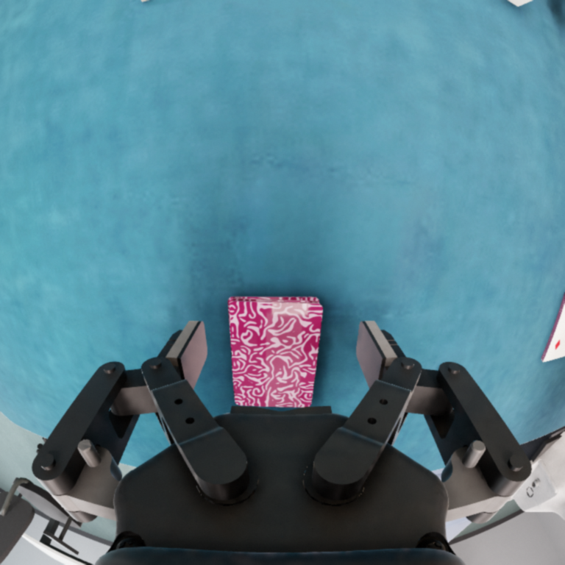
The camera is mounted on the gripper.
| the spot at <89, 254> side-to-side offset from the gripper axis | Left by 133 mm. |
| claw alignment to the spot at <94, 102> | Left by 121 mm, up by 141 mm. |
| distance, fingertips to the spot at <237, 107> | 128 mm. |
